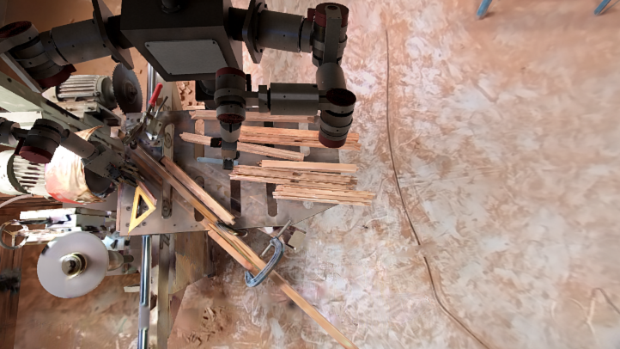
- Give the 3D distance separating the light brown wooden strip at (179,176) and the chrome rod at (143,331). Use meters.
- 0.63 meters.
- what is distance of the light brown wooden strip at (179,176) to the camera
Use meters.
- 1.23 meters.
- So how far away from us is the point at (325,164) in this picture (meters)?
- 1.24 meters.
